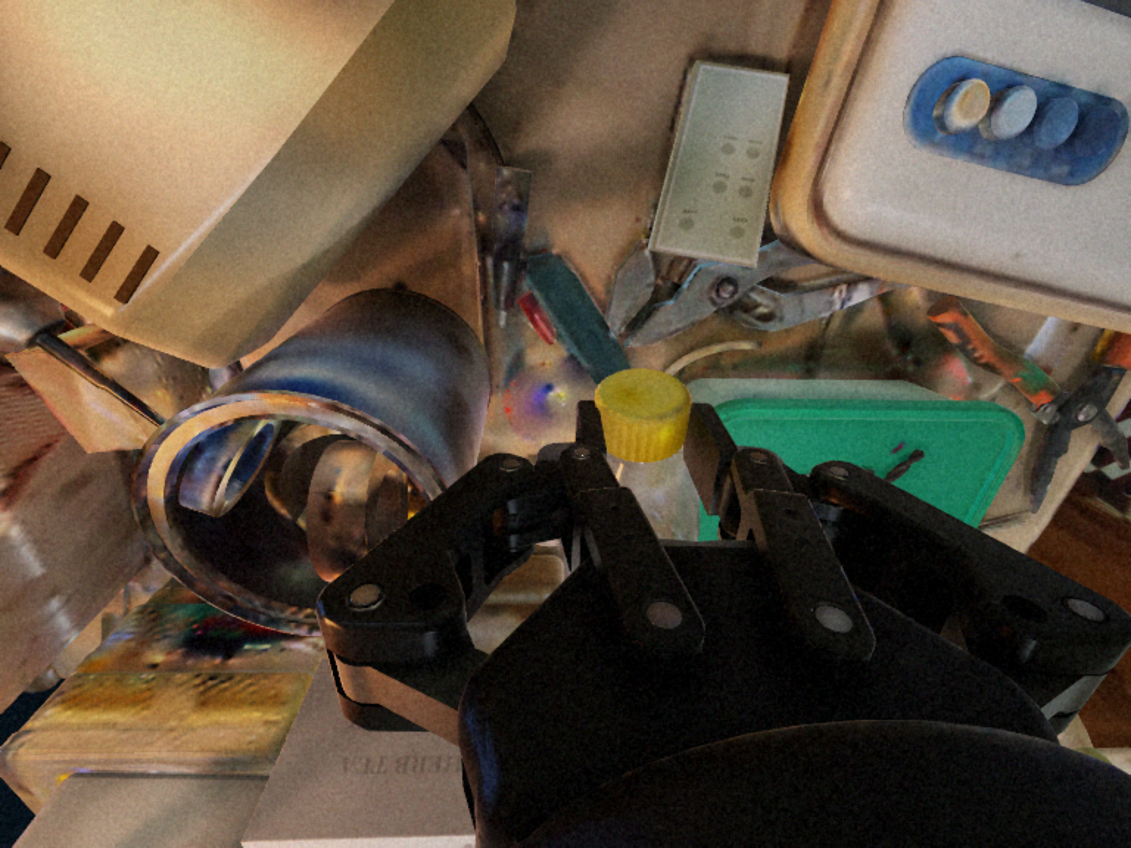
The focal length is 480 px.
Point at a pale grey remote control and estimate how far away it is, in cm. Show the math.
Location: (723, 211)
Endpoints: (671, 154), (773, 172)
Size in the image = sqrt((773 - 671)**2 + (172 - 154)**2) = 104 px
Real size ~ 4.7 cm
Depth = focal length * real size / size in the image = 480 * 4.7 / 104 = 21.7 cm
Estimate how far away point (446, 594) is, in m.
0.080
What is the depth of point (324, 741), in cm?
21.4
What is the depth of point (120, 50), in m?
0.107
